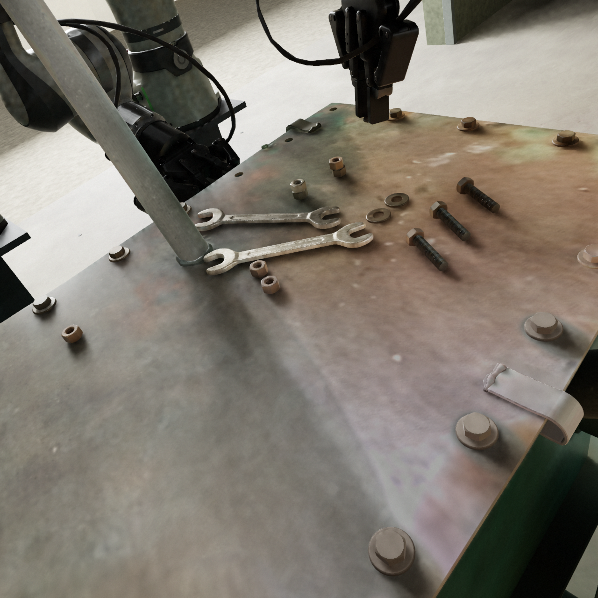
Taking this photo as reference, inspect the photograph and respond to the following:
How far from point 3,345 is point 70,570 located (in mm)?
252

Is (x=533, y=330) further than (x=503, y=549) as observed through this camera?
No

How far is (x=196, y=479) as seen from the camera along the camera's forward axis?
1.037ft

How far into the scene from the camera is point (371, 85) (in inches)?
19.65

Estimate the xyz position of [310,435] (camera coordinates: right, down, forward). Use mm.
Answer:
(7, 86, 321)

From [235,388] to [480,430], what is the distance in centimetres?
16.7

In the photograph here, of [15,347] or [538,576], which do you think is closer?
[15,347]

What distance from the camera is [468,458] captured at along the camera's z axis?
0.286 metres

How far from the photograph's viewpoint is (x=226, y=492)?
30.4 cm

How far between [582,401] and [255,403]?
13.01 inches

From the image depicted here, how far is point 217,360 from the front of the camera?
38.9 centimetres

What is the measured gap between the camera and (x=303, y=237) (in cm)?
48.6

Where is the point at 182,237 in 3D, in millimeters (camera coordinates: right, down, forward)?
(-111, -59, 485)

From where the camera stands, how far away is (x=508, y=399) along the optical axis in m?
0.305

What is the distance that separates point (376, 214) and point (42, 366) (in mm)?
329

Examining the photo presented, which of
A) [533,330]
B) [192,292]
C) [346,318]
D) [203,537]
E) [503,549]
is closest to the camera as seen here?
[203,537]

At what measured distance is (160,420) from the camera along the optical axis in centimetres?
35.8
